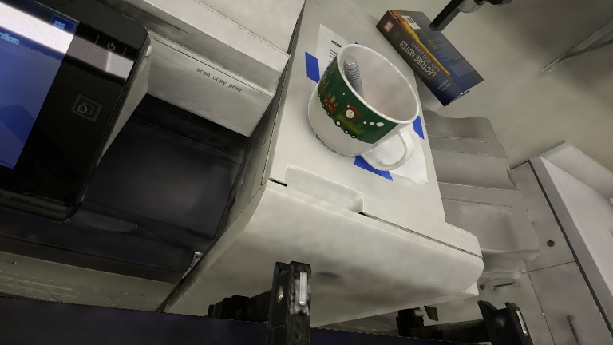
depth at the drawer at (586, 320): 92.8 centimetres
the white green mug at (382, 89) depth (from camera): 39.6 centimetres
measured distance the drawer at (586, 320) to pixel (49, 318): 135.6 centimetres
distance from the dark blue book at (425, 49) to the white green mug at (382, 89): 29.9 centimetres
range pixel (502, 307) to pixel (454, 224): 92.9 centimetres
